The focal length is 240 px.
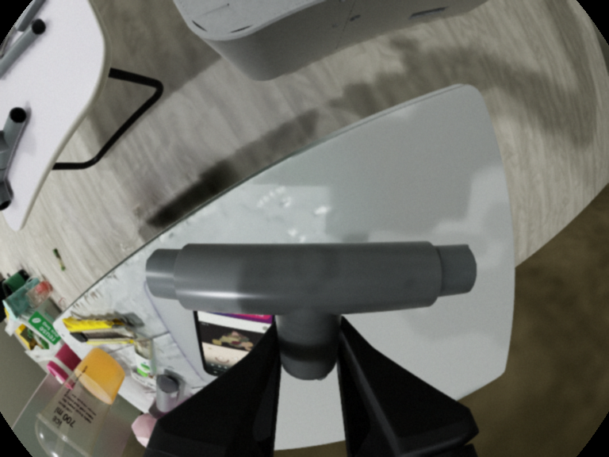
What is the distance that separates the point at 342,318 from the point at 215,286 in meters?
0.06

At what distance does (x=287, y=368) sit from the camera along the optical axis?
9.3cm

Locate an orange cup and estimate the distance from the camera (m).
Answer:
(94, 386), 0.187 m

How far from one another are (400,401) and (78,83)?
33.9 centimetres

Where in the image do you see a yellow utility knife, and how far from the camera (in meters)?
[78,329], 0.199 meters

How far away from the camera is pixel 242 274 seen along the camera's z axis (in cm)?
7.4

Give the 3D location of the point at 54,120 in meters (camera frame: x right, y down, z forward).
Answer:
(-0.292, -0.125, 0.157)

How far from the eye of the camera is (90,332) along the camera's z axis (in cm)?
20.1

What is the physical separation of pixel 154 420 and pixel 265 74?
20.76 inches

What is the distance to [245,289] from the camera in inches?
2.90

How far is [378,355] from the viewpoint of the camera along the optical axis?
66mm

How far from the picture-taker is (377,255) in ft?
0.25

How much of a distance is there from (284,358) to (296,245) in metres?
0.05

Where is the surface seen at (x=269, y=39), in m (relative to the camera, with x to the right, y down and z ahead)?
(-0.034, -0.182, 0.186)

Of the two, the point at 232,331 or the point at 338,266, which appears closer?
the point at 338,266

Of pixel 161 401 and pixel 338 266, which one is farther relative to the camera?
pixel 161 401

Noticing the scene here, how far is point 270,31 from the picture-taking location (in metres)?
0.17

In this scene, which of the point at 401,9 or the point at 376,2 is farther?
the point at 401,9

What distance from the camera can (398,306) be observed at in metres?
0.08
